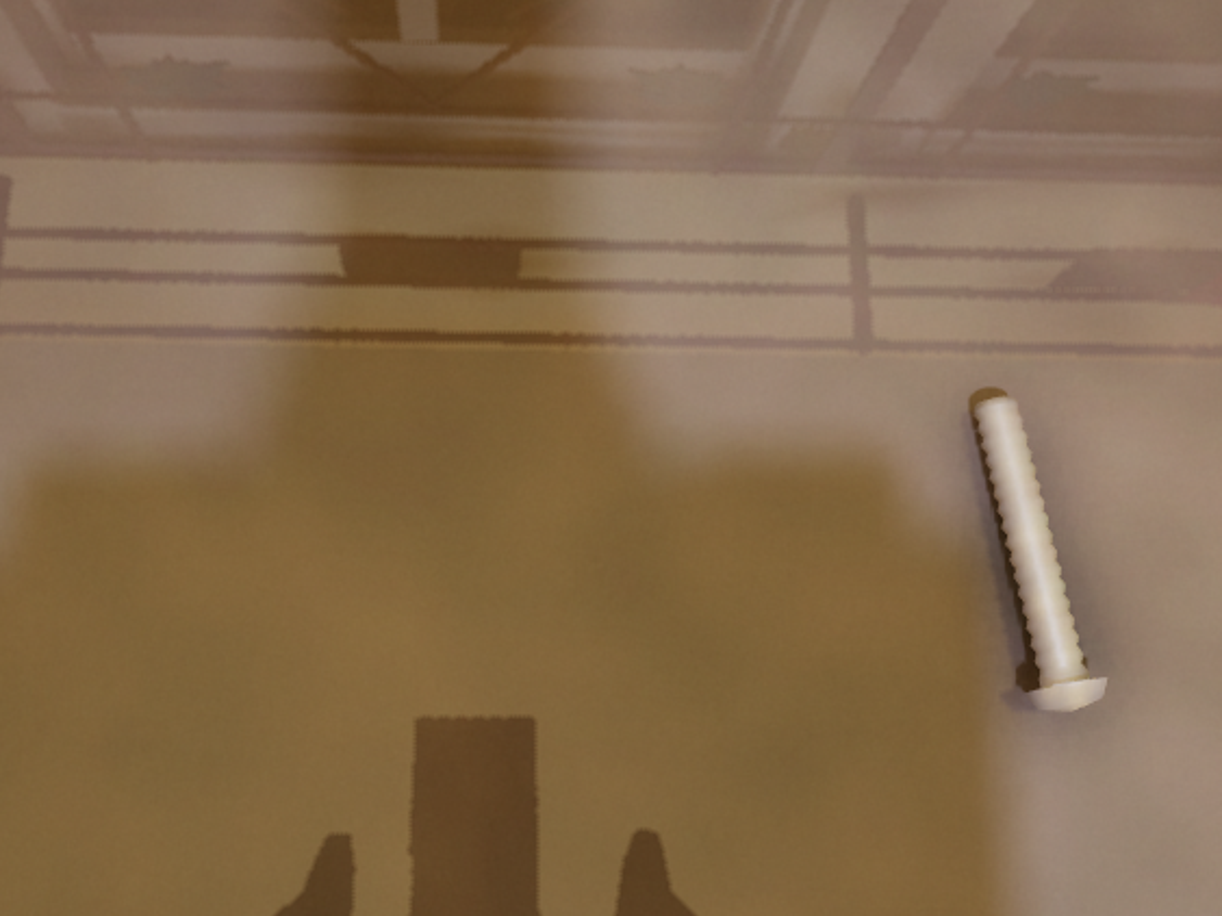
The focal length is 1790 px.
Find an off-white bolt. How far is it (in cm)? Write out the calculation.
Location: (1047, 632)
Endpoints: (976, 405), (1073, 709)
Size in pixels = √((1073 - 976)² + (709 - 405)²) = 319 px
Real size ≈ 3.1 cm
Distance = focal length · real size / size in pixels = 1790 · 3.1 / 319 = 17.4 cm
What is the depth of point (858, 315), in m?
0.19
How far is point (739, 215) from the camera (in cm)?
19.1
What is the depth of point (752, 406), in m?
0.19
